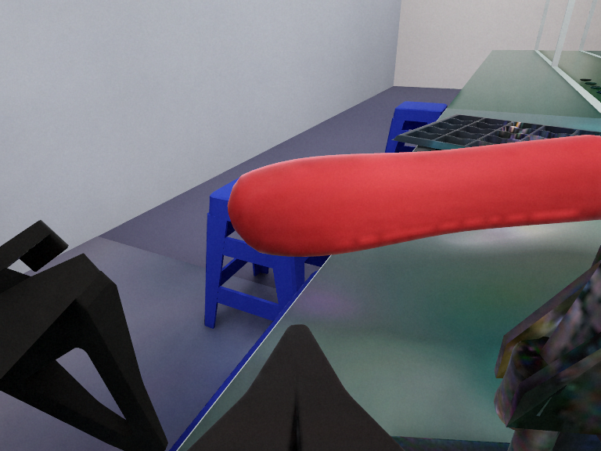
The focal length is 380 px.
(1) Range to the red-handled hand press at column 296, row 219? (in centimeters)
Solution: 6.5 centimeters.
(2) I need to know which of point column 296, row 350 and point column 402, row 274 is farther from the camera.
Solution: Point column 402, row 274.
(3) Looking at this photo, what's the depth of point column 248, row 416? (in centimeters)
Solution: 5.0 centimeters.
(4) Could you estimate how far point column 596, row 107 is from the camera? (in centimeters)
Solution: 108.0 centimeters.
